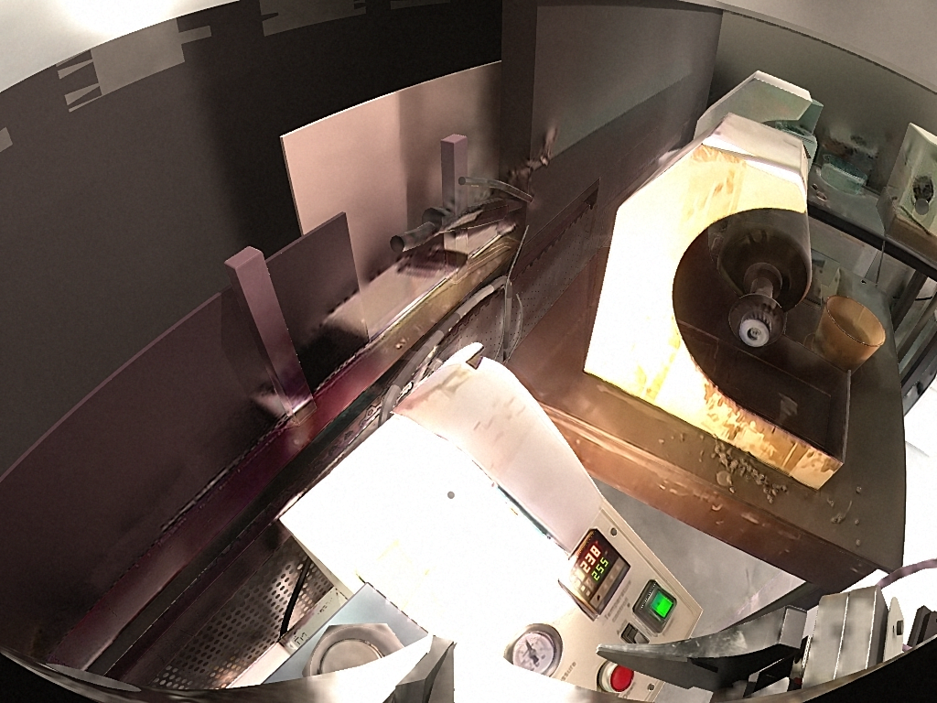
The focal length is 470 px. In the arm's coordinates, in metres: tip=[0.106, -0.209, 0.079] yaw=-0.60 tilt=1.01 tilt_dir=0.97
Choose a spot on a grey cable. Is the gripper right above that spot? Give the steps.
Grey cable: pixel (385, 416)
Where the gripper would land: (455, 659)
Error right in the image ≈ -0.056 m
Error up in the image ≈ 0.183 m
Image right, in the arm's axes = (cos(yaw), sin(yaw)) = (cos(-0.60), sin(-0.60)) = (0.825, -0.565)
Image up, in the arm's axes = (-sin(yaw), cos(yaw)) = (0.565, 0.825)
Move = error right × image right + error up × image up = -0.056 × (0.825, -0.565) + 0.183 × (0.565, 0.825) = (0.057, 0.183) m
New position = tip + move = (0.106, -0.209) + (0.057, 0.183) = (0.163, -0.026) m
Distance to move = √(0.057² + 0.183²) = 0.192 m
Lined up (within 0.02 m)? 0.192 ≥ 0.02, so no
